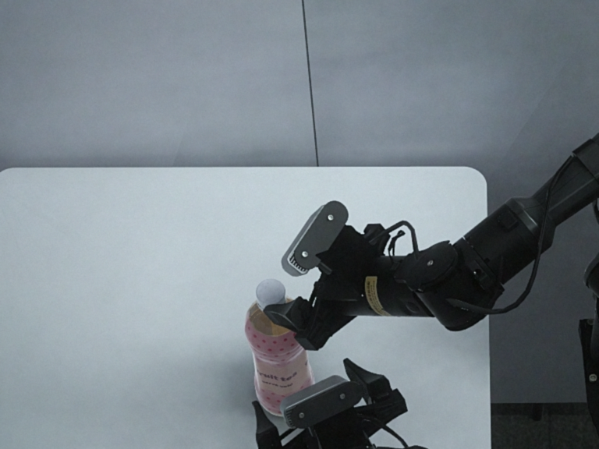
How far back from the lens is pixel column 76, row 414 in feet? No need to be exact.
approx. 7 feet
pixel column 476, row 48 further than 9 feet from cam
no
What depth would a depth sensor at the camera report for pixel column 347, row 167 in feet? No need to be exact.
approx. 7 feet
